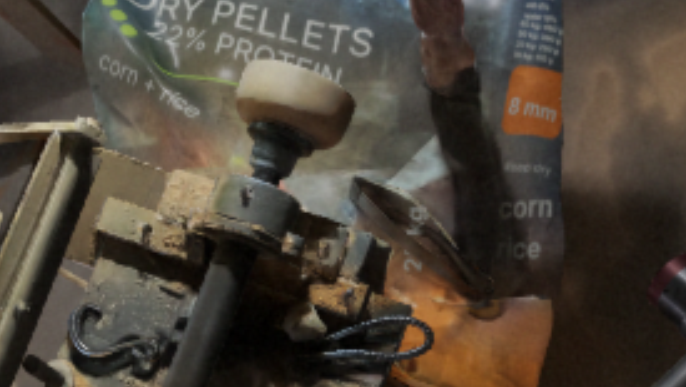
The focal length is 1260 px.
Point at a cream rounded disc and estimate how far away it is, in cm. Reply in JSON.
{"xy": [278, 81], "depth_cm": 133.8}
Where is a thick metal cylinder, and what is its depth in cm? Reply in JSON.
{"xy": [203, 323], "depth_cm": 134.6}
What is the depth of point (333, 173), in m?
1.698
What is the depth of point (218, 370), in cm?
143.4
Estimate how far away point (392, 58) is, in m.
1.658
